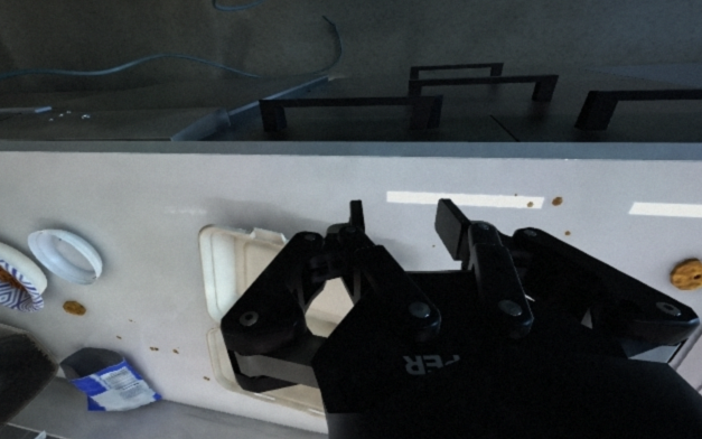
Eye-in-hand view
Question: What depth does the camera see the white plastic lid at (74,259) at?
Answer: 39.2 cm

Question: how about point (635,267), is it farther than 18 cm from the camera
Yes or no?
Answer: yes

Question: Can you tell if point (193,364) is more than 20 cm away from the camera? Yes or no?
Answer: yes

Question: Which is closer: point (693,401), point (567,177)?
Answer: point (693,401)

Question: For the log: distance between the white plastic lid at (74,259) and point (167,38)?
Answer: 101.8 cm

Question: How far does the camera sit from point (167,38)?
Answer: 103.0 cm

Question: depth of point (427,314)
Answer: 7.4 cm

